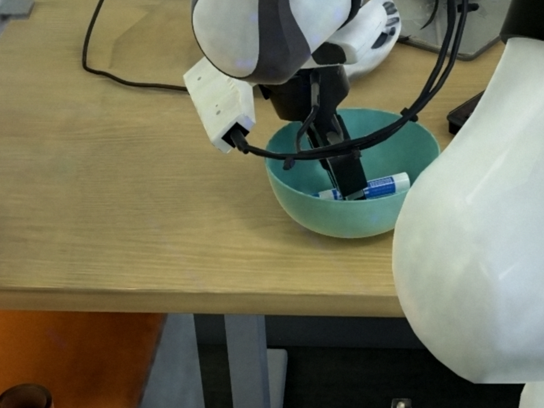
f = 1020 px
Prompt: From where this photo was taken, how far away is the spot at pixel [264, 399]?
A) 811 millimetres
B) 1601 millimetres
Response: B

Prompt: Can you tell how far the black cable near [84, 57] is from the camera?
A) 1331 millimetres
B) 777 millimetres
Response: A

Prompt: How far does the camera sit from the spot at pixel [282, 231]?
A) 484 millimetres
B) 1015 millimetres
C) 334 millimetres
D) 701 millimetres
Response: B

